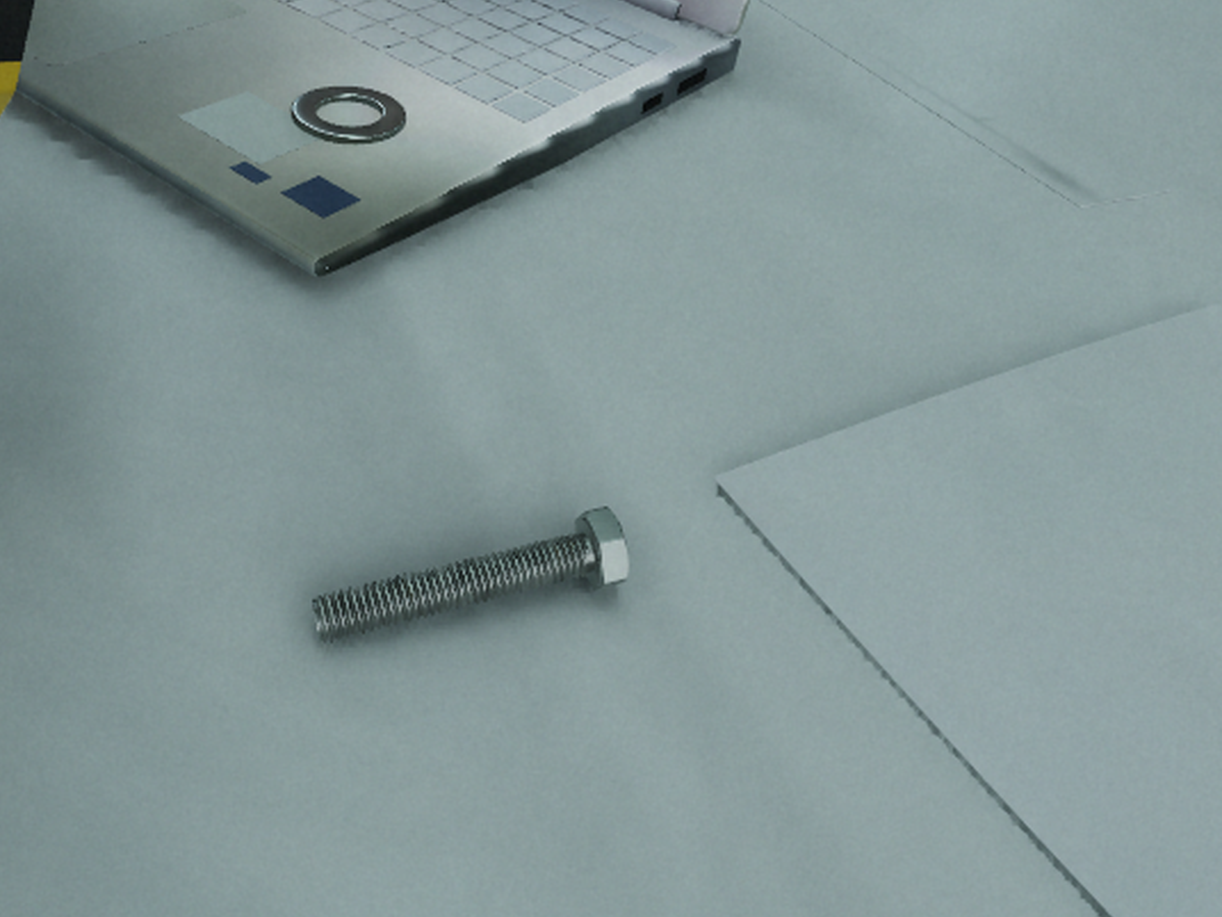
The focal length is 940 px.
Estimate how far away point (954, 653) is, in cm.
20.2
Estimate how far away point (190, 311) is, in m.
0.247
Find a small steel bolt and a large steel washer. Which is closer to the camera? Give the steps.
Small steel bolt: at (413, 598), depth ≈ 18.0 cm
Large steel washer: at (359, 133), depth ≈ 30.2 cm
Compare the depths: 18.0 < 30.2
Closer to the camera: small steel bolt
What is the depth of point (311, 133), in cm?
30.0
